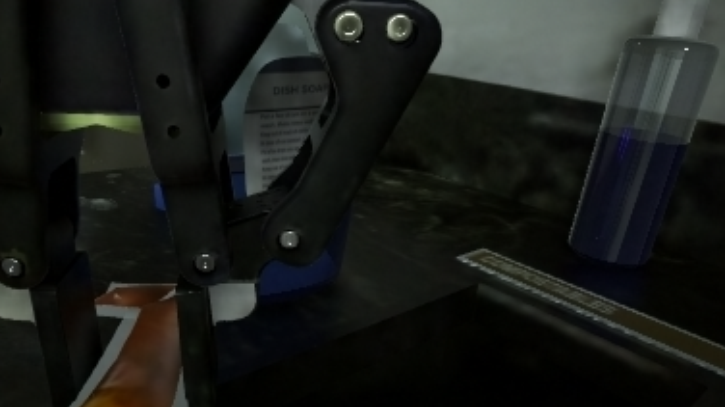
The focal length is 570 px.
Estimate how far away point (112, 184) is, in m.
0.49
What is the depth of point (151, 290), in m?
0.18
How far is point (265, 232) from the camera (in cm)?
12.4
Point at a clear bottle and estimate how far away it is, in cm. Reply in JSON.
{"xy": [644, 128], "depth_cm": 37.3}
